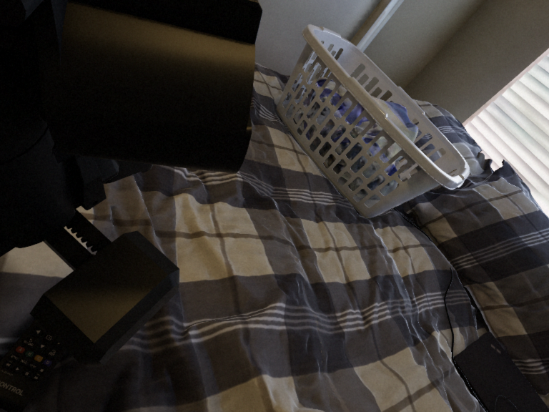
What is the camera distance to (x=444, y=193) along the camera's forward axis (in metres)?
1.118

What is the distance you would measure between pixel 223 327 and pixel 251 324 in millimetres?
38

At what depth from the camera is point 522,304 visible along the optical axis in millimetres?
874

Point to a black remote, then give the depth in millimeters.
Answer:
[23,380], 299 millimeters

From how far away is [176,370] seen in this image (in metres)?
0.369

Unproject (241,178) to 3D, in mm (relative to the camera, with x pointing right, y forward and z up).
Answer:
(-66, 648, 55)

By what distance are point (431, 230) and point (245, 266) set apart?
0.793 meters

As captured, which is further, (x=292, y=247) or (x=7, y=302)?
(x=292, y=247)

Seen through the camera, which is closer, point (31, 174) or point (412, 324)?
point (31, 174)

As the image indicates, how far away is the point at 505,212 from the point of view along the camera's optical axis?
1000 mm

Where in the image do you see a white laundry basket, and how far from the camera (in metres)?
(398, 196), 0.847 metres

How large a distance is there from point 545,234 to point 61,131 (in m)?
1.236

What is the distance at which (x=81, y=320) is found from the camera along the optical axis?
14.9 centimetres

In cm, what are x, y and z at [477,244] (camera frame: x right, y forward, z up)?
(60.4, 97.2, -11.6)

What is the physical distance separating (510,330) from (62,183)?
3.547 ft

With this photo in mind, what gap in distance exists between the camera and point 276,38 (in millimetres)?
1587

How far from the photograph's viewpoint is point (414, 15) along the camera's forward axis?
164.7cm

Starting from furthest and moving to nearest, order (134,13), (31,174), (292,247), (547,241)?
(547,241), (292,247), (31,174), (134,13)

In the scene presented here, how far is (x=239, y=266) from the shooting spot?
20.07 inches
